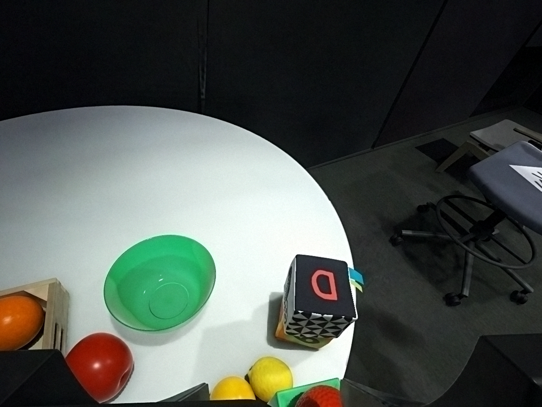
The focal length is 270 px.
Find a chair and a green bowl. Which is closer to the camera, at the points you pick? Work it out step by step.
Chair: pixel (493, 177), depth ≈ 120.7 cm
Green bowl: pixel (173, 285), depth ≈ 47.0 cm
Comparison: 47.0 < 120.7
Closer: green bowl
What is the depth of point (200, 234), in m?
0.56
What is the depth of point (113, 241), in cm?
51.6
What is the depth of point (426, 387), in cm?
109.8
